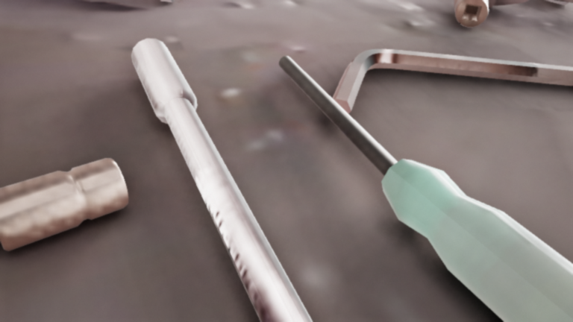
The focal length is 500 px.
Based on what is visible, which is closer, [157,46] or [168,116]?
[168,116]

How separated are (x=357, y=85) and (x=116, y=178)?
0.284ft

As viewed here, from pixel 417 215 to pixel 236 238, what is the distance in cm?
3.9

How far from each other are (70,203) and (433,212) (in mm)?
74

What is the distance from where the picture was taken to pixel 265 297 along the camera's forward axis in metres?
0.087

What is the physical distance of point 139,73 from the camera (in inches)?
5.87

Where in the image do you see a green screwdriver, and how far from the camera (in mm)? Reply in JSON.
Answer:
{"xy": [449, 215], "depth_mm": 101}

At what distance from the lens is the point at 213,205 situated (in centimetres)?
10.5

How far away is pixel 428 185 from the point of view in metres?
0.107

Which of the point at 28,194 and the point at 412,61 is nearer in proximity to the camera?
the point at 28,194

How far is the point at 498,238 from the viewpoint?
9.4 cm

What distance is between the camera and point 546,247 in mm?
94

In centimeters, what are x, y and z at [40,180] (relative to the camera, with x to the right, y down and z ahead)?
(-4.9, 0.4, 10.0)

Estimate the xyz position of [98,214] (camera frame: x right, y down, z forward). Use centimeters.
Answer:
(-4.0, 1.1, 10.6)

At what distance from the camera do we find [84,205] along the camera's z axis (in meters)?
0.102

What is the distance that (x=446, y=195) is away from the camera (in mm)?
105

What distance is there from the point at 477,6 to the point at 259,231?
0.182m

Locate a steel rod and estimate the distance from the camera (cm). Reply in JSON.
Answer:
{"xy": [257, 259], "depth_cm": 9.3}

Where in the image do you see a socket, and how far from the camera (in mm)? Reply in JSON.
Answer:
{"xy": [86, 193], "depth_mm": 102}

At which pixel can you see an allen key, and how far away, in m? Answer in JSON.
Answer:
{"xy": [390, 57], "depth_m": 0.182}

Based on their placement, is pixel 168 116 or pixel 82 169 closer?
pixel 82 169
